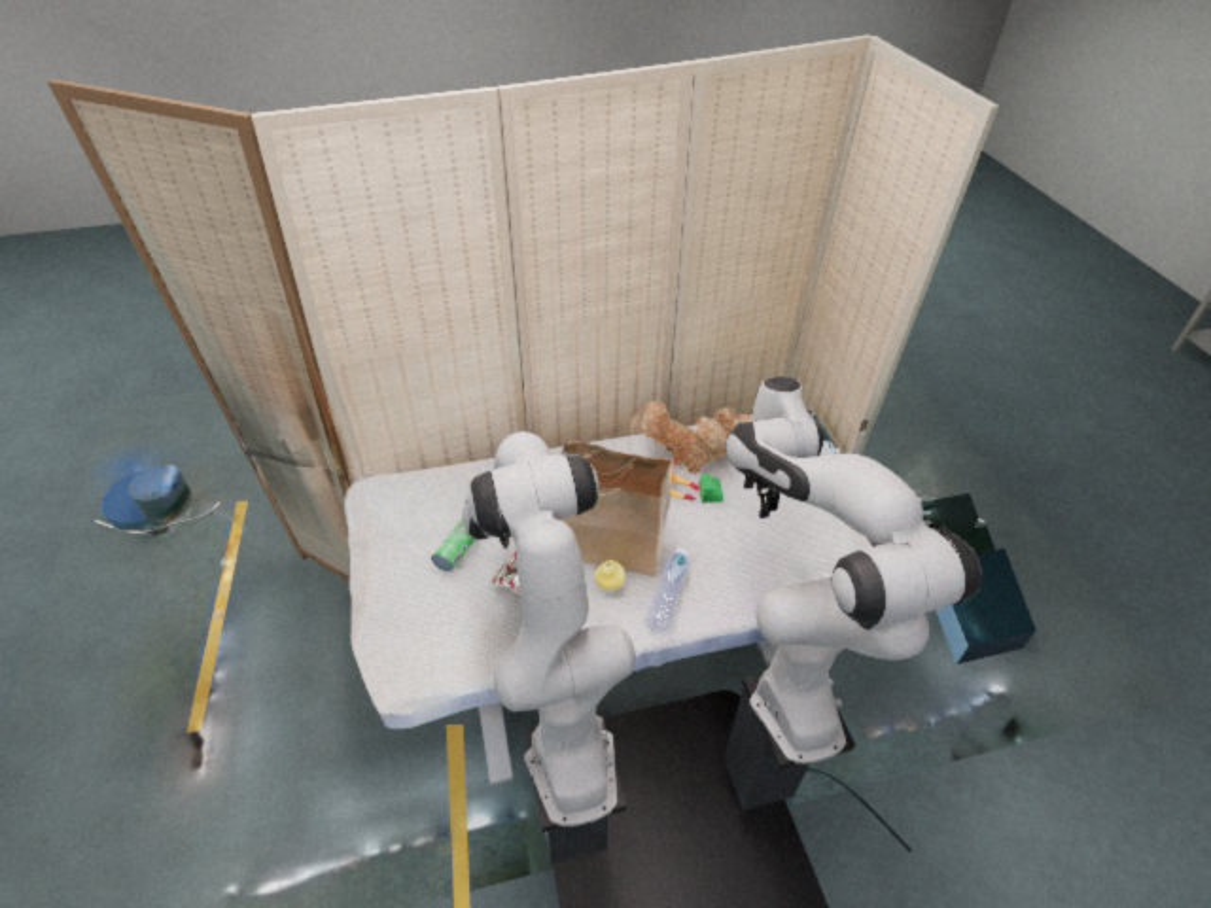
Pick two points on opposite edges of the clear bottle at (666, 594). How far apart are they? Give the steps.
True size ≈ 21.4 cm
Opposite edges: (654, 631), (681, 552)
Size in pixels = √((681 - 654)² + (631 - 552)²) = 83 px
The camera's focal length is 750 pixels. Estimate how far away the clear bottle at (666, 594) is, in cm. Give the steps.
Distance = focal length × true size / size in pixels = 750 × 21.4 / 83 = 193.4 cm
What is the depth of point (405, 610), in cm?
183.1
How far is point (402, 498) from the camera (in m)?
2.088
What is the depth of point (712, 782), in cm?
210.7
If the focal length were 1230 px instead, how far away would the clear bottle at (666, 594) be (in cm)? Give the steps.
Distance = focal length × true size / size in pixels = 1230 × 21.4 / 83 = 317.1 cm
